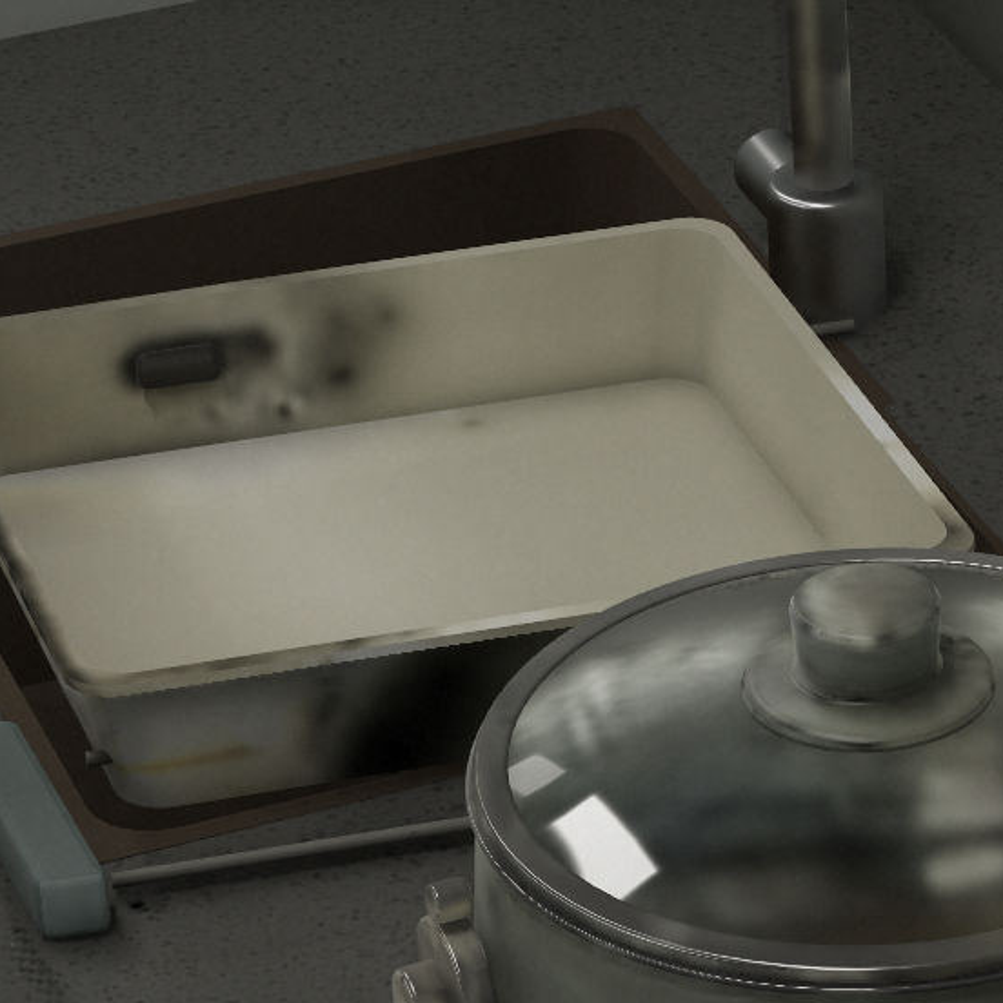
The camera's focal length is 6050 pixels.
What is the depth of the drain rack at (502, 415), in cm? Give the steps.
Physical size ≈ 30.9 cm
Opposite edges: (5, 574), (897, 437)
Size in the image = √((897 - 5)² + (574 - 437)²) = 902 px
Distance from the camera = focal length × physical size / size in the image = 6050 × 30.9 / 902 = 207.3 cm
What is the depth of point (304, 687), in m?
1.987
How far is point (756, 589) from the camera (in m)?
1.824
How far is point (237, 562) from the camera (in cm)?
214.0
